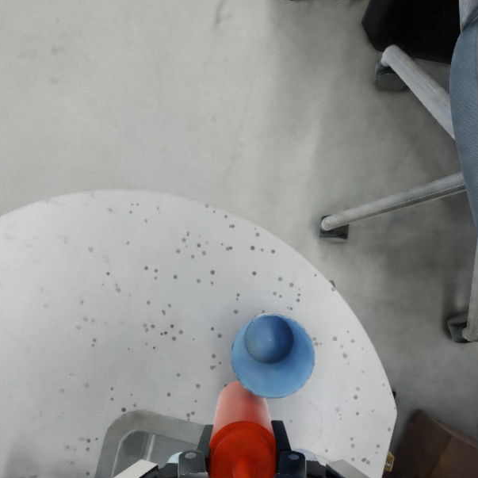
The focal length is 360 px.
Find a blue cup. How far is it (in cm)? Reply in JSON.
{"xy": [268, 363], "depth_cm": 27.0}
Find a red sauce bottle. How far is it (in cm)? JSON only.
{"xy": [247, 441], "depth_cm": 16.5}
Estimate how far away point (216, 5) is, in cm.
84.4
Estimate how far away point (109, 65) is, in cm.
84.8
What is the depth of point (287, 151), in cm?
83.6
